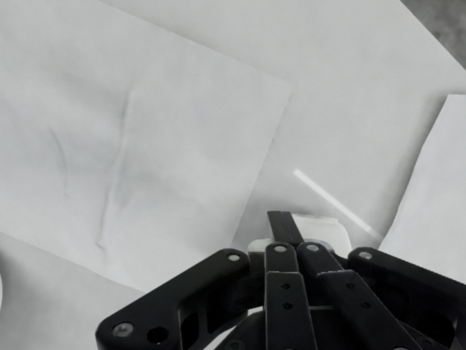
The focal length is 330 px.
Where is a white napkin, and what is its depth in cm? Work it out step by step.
Location: (187, 129)
Edges: (53, 253), (147, 21)
Apparent size = √((147 − 53)² + (253 − 21)²) = 250 px
Actual size ≈ 17.2 cm
Distance from the camera = focal length × actual size / apparent size = 330 × 17.2 / 250 = 22.7 cm
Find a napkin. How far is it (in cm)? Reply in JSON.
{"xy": [462, 220], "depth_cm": 23.9}
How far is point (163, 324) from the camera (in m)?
0.089
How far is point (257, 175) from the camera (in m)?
0.225
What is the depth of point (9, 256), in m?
0.252
